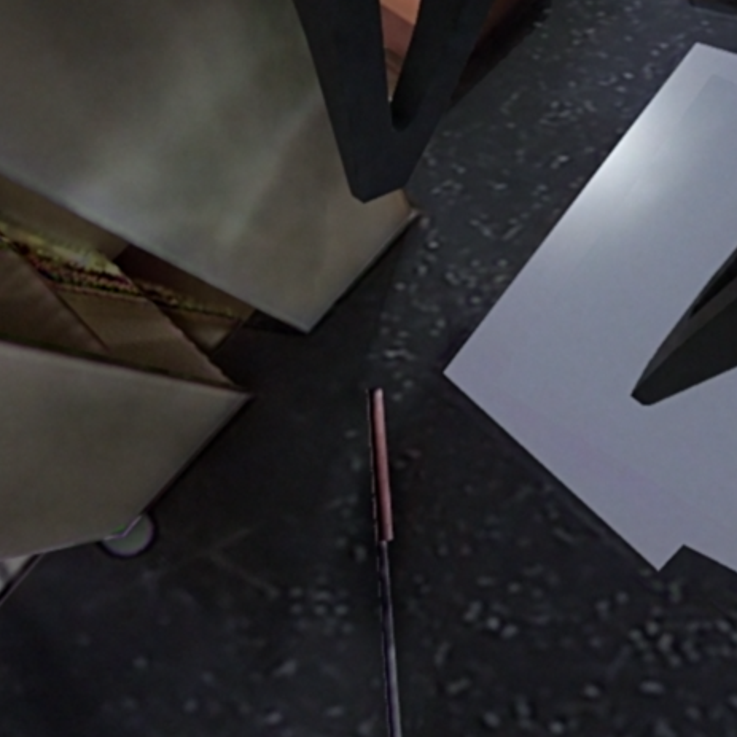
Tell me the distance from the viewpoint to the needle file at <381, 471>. about 17.1 centimeters
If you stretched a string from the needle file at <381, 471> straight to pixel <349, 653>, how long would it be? about 5.0 centimeters
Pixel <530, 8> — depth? about 18.0 centimeters
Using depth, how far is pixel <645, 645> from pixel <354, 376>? about 11.4 centimeters
